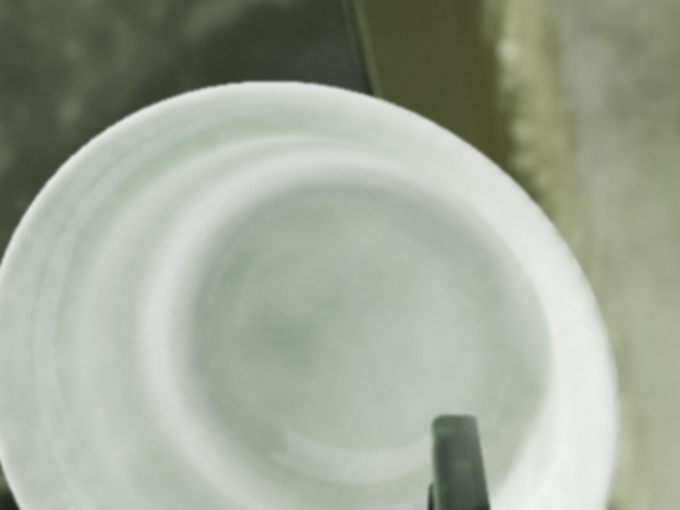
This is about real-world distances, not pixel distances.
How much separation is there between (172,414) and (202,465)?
1.4cm

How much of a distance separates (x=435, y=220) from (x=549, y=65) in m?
0.147

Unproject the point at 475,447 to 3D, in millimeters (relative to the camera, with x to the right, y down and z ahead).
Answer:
(19, 27, 148)

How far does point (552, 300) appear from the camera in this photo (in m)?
0.182

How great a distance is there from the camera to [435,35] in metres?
0.305

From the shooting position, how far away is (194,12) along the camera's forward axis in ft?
0.770

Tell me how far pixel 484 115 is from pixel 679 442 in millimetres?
136

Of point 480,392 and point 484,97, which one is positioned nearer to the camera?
point 480,392

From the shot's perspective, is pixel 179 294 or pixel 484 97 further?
pixel 484 97

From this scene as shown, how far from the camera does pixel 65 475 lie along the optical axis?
0.706ft

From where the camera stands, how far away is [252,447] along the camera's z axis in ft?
0.811

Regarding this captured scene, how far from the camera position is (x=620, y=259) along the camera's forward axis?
0.362 m

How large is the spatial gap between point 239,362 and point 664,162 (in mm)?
179

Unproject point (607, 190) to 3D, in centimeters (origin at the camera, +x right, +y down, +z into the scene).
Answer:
(8.9, -2.1, 35.8)

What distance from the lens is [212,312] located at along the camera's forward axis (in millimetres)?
242

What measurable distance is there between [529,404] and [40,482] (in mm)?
99

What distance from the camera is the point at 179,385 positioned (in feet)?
0.804

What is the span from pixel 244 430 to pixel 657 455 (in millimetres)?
188

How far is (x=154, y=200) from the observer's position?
0.215 m

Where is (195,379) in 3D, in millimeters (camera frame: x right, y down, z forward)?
(-33, 28, 246)
